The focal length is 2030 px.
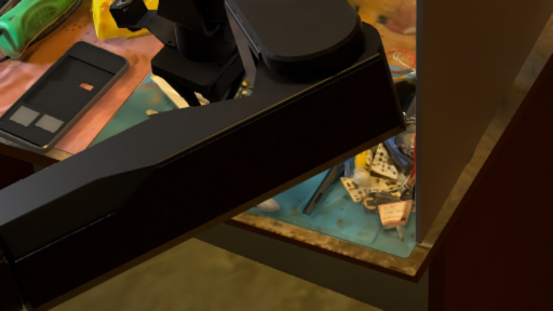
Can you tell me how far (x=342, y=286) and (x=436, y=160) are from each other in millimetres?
1087

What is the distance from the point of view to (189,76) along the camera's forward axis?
1895 mm

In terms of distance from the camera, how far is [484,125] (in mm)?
2002

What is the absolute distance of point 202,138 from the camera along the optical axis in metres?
1.523

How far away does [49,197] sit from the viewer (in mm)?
1512

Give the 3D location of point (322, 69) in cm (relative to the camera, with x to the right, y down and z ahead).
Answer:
(3.5, -6.5, 154.9)

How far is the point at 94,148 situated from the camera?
1556mm

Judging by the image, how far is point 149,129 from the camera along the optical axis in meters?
1.557

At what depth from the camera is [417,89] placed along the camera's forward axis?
5.805 feet

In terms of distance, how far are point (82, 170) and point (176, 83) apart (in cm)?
41.9

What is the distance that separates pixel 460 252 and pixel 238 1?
524 millimetres

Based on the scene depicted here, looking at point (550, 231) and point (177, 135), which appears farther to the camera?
point (550, 231)

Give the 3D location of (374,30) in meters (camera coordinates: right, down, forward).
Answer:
(0.076, -0.098, 1.591)

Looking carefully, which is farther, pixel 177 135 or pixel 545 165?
pixel 545 165

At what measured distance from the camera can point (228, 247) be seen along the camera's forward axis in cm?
302.5

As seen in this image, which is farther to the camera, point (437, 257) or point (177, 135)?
point (437, 257)

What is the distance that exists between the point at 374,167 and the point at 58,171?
499 millimetres
